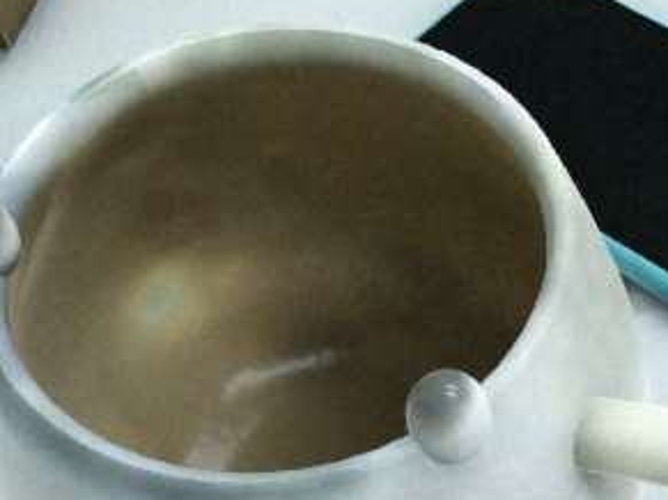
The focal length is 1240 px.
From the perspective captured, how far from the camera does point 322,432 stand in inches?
10.54

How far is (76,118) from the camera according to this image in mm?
202

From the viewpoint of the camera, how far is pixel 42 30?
1.207ft

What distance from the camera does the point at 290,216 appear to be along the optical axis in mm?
264

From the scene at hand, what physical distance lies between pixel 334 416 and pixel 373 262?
35 millimetres

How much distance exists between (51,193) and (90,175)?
0.01 m

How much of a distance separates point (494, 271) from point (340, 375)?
1.69 inches

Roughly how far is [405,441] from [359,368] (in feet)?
0.39

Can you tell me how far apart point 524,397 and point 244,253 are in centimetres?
11.5

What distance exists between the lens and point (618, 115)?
12.13 inches

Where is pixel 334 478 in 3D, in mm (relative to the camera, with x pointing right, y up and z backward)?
(0, -29, -156)

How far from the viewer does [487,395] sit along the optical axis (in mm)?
159

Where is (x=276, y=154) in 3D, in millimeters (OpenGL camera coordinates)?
(-11, 18, -246)

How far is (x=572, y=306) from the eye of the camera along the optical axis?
0.17 m

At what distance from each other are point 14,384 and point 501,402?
0.07m

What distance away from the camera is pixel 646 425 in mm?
167

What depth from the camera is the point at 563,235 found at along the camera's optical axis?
0.569ft

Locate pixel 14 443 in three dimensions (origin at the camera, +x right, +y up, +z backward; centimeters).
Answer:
(-4.4, -2.7, -17.6)
